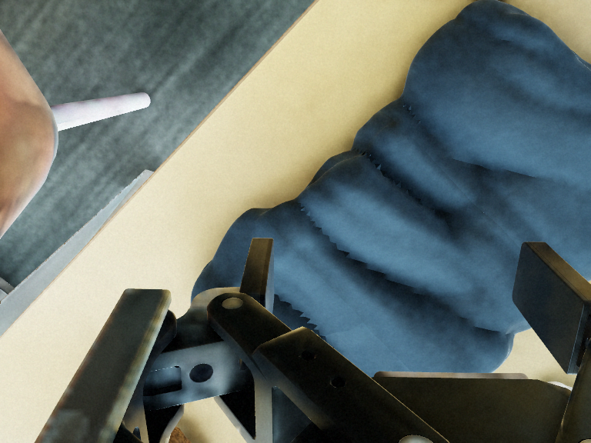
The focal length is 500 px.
1. What's the depth to point (136,234)? Answer in a sentence.
Measured from the camera, point (136,234) is 26.0 cm away.
2. I need to know which is nearer the camera, point (29,89) or point (59,384). Answer in a sentence.
Out of point (29,89) and point (59,384), closest to the camera is point (59,384).
3. Give the 3D distance separating point (585,419) and point (446,11). Answer in a sentence.
Measured in 3D, the distance from point (585,419) to point (446,11) is 18.5 cm.
